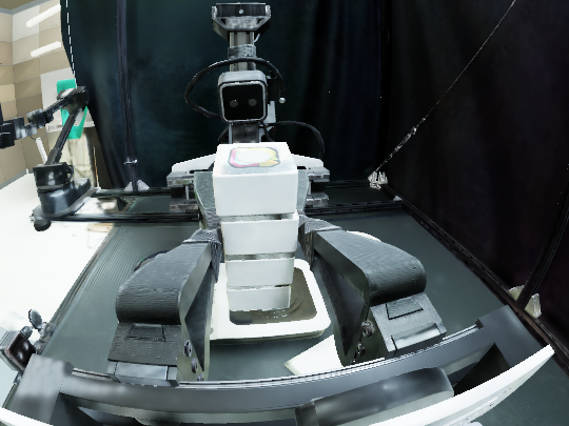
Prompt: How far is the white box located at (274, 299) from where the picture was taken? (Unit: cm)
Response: 16.7

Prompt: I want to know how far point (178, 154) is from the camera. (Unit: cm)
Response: 74.8

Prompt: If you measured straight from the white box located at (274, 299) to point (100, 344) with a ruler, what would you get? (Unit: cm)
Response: 30.6

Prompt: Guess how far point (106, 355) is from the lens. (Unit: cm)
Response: 29.2

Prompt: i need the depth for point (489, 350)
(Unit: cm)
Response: 6.4

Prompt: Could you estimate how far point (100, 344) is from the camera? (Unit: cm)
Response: 30.4

